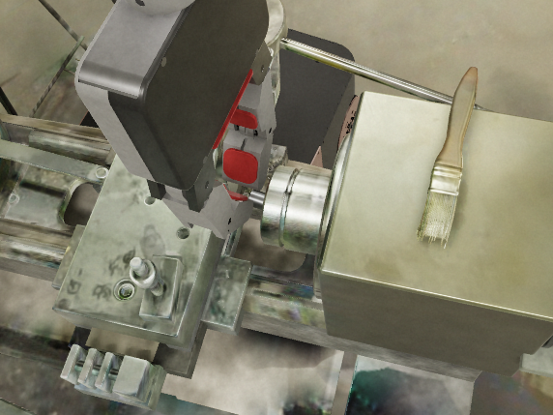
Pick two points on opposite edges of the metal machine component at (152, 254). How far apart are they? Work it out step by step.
Real size ≈ 18.4 cm
Edge pixels: (53, 281), (241, 230)
Apparent size = √((241 - 53)² + (281 - 230)²) = 195 px
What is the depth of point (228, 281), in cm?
65.1
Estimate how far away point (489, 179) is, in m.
0.51
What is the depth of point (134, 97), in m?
0.35
